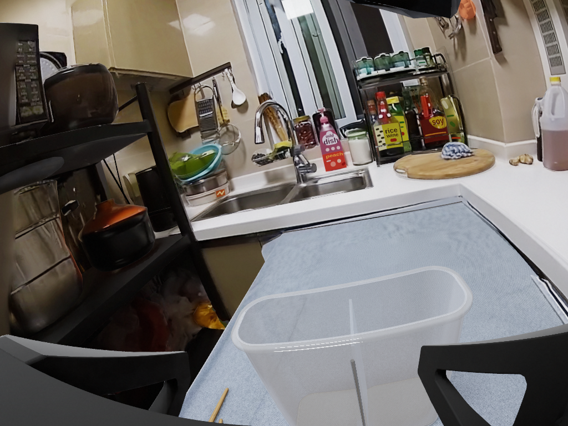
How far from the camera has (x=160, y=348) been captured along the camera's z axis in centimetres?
68.0

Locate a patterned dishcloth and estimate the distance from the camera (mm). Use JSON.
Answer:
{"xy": [454, 147], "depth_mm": 755}

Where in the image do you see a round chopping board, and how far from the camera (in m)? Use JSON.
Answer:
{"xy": [415, 166], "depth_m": 0.785}

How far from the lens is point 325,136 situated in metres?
1.160

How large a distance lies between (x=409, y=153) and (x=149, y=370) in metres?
1.166

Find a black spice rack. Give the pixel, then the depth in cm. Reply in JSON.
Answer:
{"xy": [409, 78], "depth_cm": 94.3}

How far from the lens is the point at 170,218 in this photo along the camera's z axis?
961 millimetres

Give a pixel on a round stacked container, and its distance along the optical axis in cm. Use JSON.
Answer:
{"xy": [204, 189], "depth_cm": 123.5}

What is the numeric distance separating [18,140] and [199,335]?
88.7 cm

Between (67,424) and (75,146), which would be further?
(75,146)

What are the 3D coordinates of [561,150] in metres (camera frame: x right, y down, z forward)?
(0.728, -0.165, 0.424)

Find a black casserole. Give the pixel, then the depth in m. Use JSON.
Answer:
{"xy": [107, 243], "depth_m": 0.612}

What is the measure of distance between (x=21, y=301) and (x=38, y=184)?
9.68 inches

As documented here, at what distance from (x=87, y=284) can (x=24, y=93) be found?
1.783 ft

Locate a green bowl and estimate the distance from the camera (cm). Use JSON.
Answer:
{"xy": [208, 163], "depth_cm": 117.8}

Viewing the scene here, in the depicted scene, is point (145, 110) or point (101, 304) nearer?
point (101, 304)

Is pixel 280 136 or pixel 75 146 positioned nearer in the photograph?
pixel 75 146

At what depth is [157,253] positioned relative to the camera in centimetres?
73.2

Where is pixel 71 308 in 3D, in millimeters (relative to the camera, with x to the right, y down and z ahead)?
(-521, 233, 488)

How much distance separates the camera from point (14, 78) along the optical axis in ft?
0.994

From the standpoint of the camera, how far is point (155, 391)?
2.197ft

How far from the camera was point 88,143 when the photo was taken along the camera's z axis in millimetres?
530

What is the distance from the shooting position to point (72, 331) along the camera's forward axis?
39.2cm
